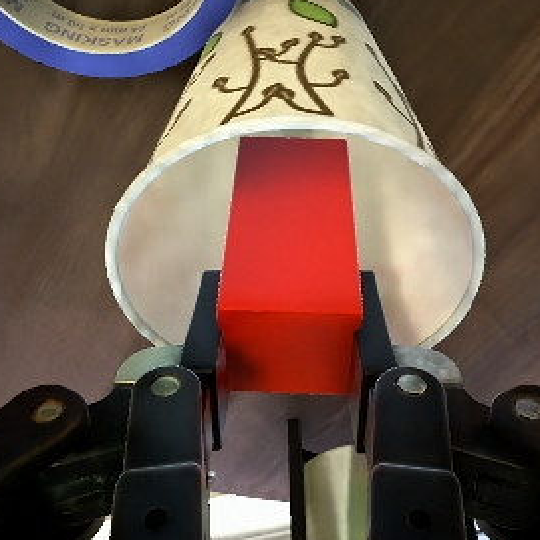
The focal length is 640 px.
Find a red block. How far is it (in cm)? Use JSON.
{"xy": [294, 231], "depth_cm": 14.0}
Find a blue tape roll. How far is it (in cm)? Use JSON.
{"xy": [84, 38], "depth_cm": 21.2}
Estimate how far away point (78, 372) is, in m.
0.361
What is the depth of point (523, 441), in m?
0.098
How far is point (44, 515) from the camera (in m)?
0.107
